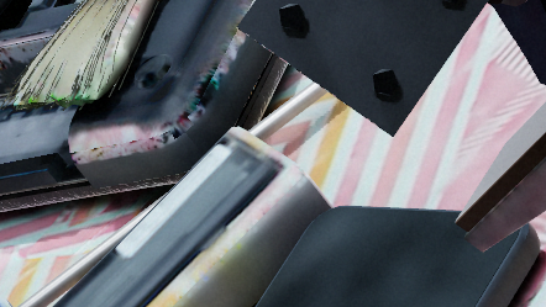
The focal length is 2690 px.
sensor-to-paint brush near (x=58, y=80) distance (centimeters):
76.4
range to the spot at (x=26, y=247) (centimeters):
79.3
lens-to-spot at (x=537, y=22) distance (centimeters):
41.0
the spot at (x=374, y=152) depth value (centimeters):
72.7
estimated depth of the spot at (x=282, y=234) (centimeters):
69.7
